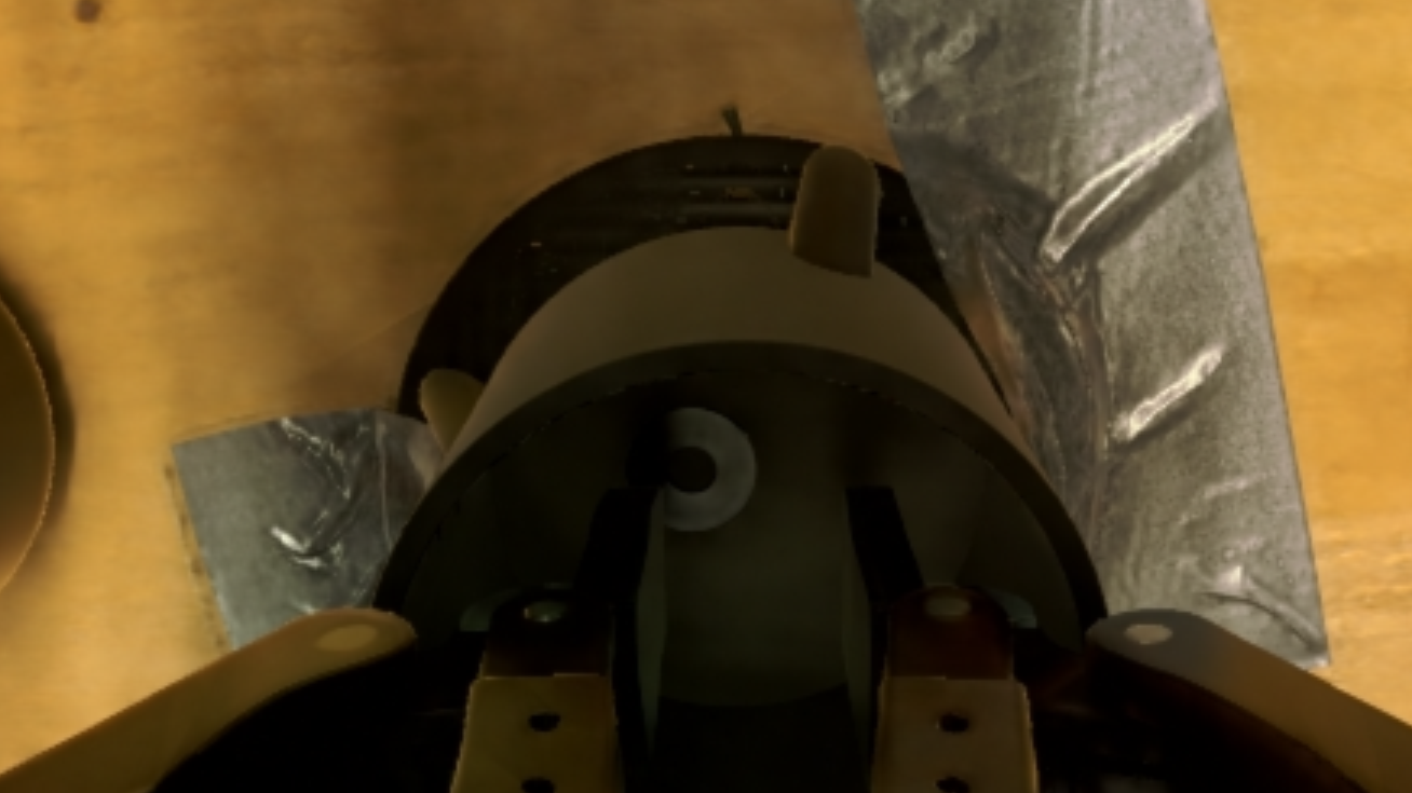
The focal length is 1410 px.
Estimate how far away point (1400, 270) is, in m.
0.21
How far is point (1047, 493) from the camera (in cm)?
14.4
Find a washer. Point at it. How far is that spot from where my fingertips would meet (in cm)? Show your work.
Where the fingertips would meet: pixel (750, 558), depth ≈ 18.5 cm
Washer: pixel (723, 441), depth ≈ 20.6 cm
Forward = object depth - fingertip depth = 20.6 - 18.5 = 2.1 cm
Right of the fingertips ≈ -0.4 cm
Down from the fingertips ≈ -1.3 cm
Distance = √(forward² + right² + down²) = √(2.1² + (-0.4)² + (-1.3)²) = 2.5 cm
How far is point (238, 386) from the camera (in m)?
0.21
